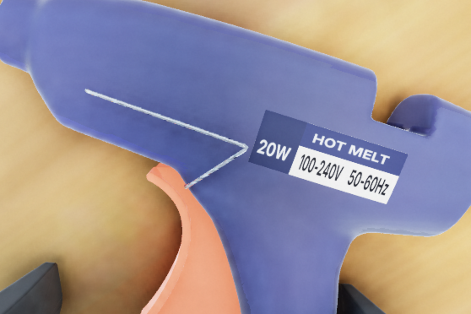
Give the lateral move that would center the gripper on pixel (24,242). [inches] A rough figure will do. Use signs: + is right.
-2

